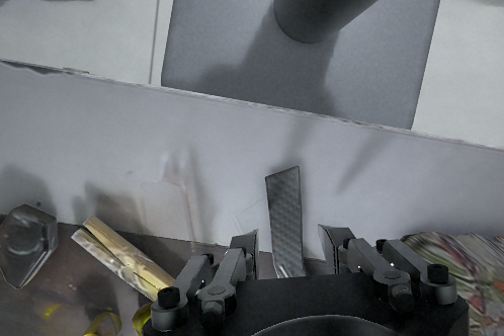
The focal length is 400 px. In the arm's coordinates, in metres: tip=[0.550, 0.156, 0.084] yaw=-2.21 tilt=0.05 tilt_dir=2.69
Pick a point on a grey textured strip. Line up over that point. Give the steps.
Grey textured strip: pixel (283, 208)
Where the gripper would land: (287, 226)
Gap right in the picture: about -0.002 m
Gap up in the picture: about 0.011 m
Picture right, in the arm's axes = (cos(yaw), sin(yaw)) = (cos(-2.21), sin(-2.21)) = (-0.597, -0.803)
Picture up, in the arm's axes = (-sin(yaw), cos(yaw)) = (0.803, -0.597)
Move = gap right * picture right + gap up * picture up = -0.002 * (-0.597, -0.803) + 0.011 * (0.803, -0.597) = (0.010, -0.005) m
Goal = tip + move = (0.550, 0.156) + (0.010, -0.005) = (0.560, 0.151) m
Distance to move = sqrt(0.010^2 + (-0.005)^2) = 0.011 m
Lined up to begin with (within 0.02 m)? 0.011 < 0.02, so yes
